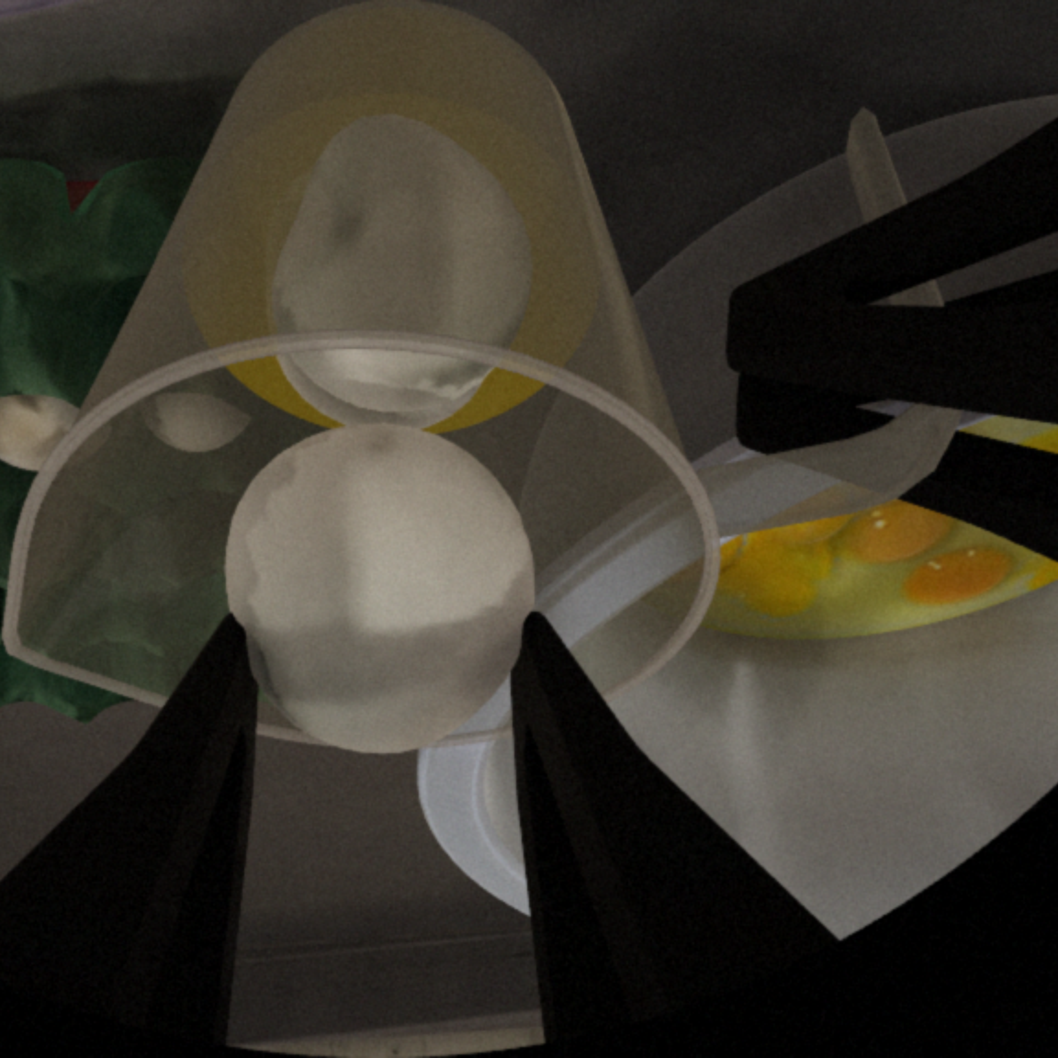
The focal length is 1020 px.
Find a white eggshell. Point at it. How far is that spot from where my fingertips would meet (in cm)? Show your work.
Where the fingertips would meet: at (384, 640), depth: about 14.1 cm
White eggshell: at (395, 596), depth: about 12.1 cm
Forward = object depth - fingertip depth = 12.1 - 14.1 = -2.0 cm
Right of the fingertips: about 0.1 cm
Down from the fingertips: about -0.7 cm
Distance = sqrt(forward^2 + right^2 + down^2) = sqrt((-2.0)^2 + 0.1^2 + (-0.7)^2) = 2.1 cm
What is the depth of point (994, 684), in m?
0.49
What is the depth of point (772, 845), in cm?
48.1
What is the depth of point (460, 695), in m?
0.13
